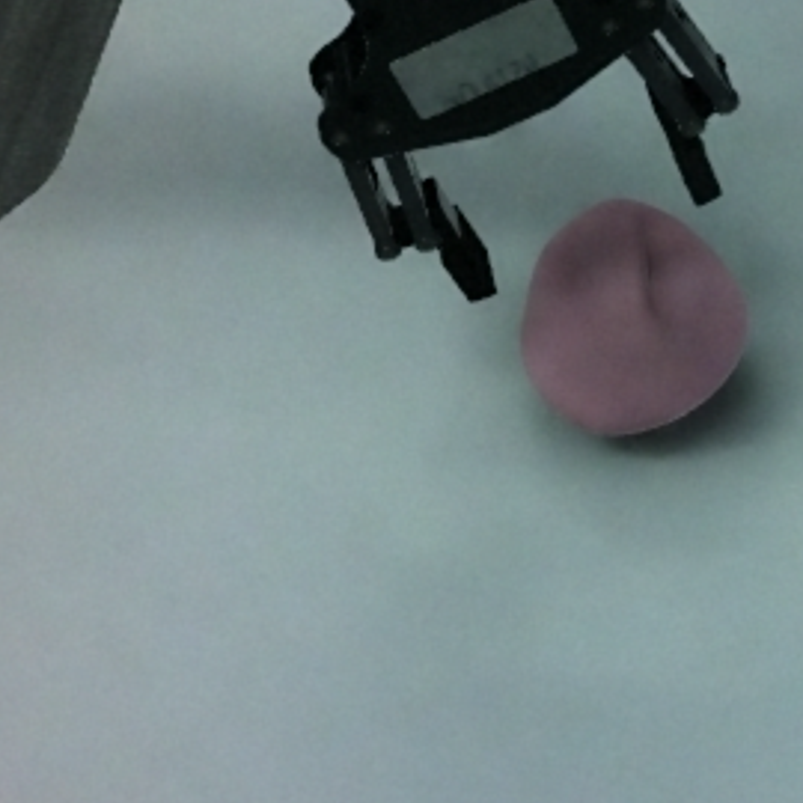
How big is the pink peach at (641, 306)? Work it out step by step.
Real size ≈ 6.5 cm
Endpoints: (544, 404), (704, 244)
Apparent size = √((704 - 544)² + (404 - 244)²) = 226 px
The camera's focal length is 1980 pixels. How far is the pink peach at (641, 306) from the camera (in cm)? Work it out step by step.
Distance from the camera = focal length · real size / apparent size = 1980 · 6.5 / 226 = 56.9 cm
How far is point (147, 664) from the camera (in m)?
0.509
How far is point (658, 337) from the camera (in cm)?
53.6
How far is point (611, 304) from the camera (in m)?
0.542
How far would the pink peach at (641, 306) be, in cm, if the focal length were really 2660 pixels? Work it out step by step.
Distance from the camera = focal length · real size / apparent size = 2660 · 6.5 / 226 = 76.5 cm
